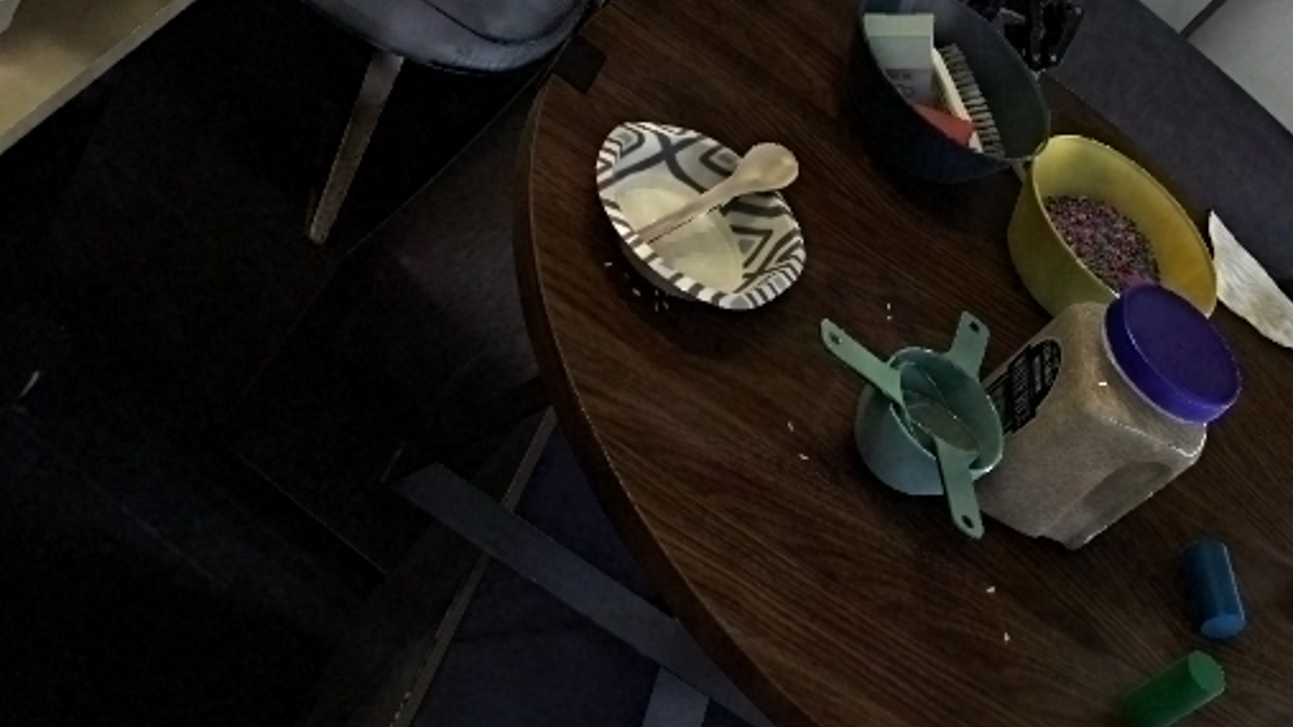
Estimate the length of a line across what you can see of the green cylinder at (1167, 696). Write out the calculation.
Actual size ≈ 6.6 cm
Endpoints: (1127, 723), (1216, 665)
Apparent size = √((1216 - 1127)² + (723 - 665)²) = 106 px
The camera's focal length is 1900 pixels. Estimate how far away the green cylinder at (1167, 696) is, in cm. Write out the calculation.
Distance = focal length × actual size / apparent size = 1900 × 6.6 / 106 = 118.3 cm
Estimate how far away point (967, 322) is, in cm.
124.2
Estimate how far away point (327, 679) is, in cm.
202.3
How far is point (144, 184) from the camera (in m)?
2.504
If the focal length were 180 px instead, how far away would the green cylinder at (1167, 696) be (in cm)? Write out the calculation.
Distance = focal length × actual size / apparent size = 180 × 6.6 / 106 = 11.2 cm
